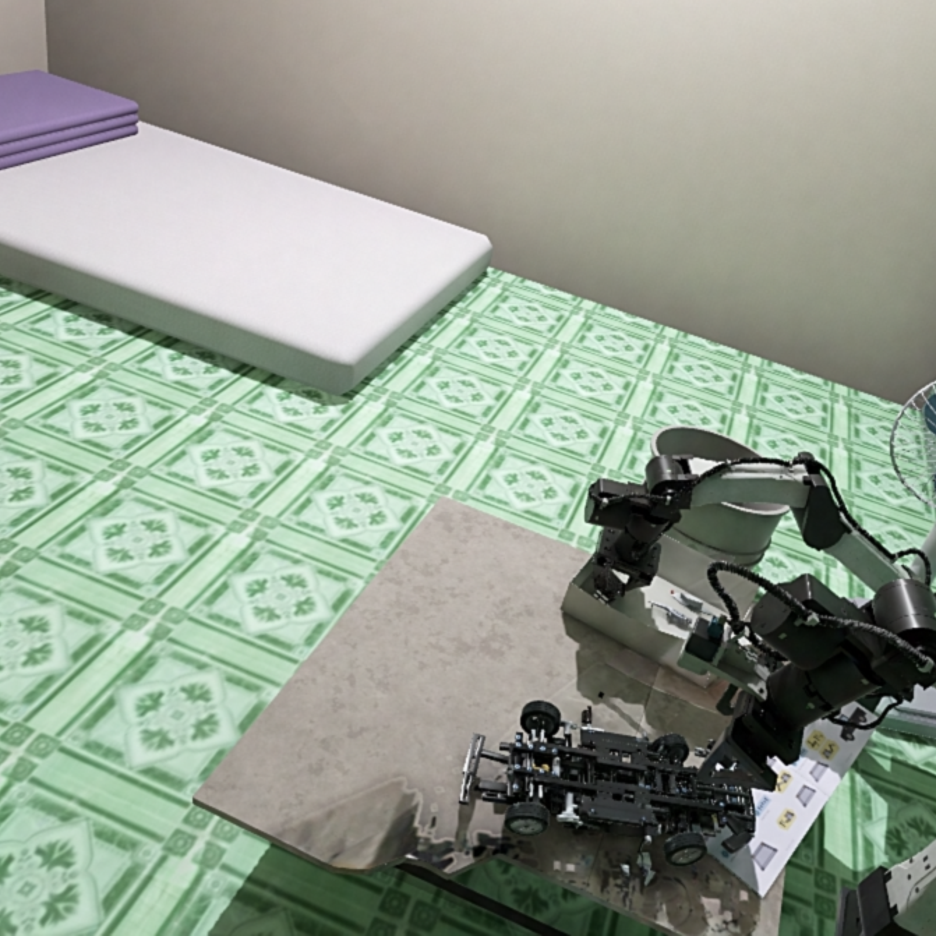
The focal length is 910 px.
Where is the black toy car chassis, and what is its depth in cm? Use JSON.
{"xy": [543, 779], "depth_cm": 110.5}
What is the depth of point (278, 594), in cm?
169.1
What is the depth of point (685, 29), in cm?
274.8
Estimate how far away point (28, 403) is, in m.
2.00
